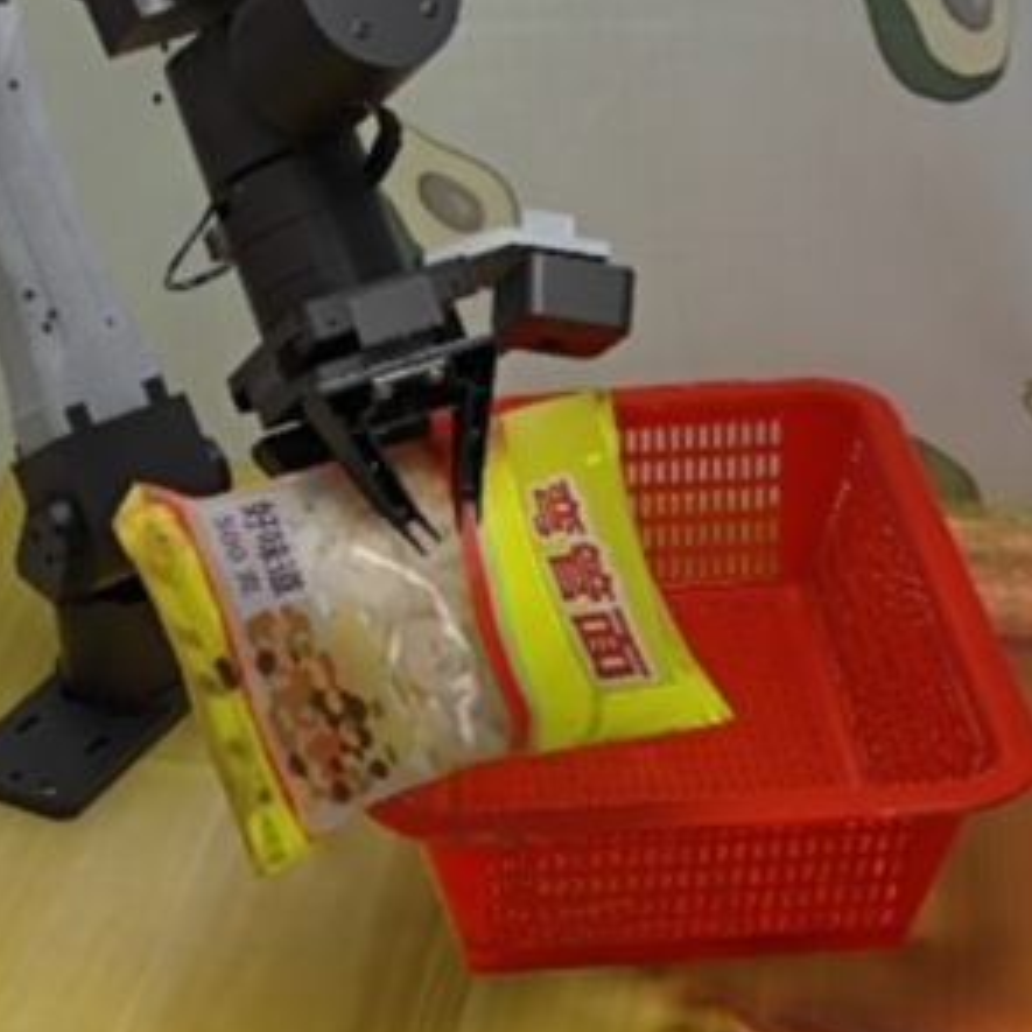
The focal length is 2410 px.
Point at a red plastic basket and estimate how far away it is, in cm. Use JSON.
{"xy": [536, 827], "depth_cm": 88.0}
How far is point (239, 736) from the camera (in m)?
0.812
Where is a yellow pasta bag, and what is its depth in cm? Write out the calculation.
Location: (488, 652)
Edges: (189, 685), (637, 531)
Size in the image = sqrt((637 - 189)^2 + (685 - 531)^2) = 474 px
Real size: about 16.9 cm
Distance from the camera = focal length * real size / size in the image = 2410 * 16.9 / 474 = 85.9 cm
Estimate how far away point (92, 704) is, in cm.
112.9
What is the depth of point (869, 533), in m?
1.076
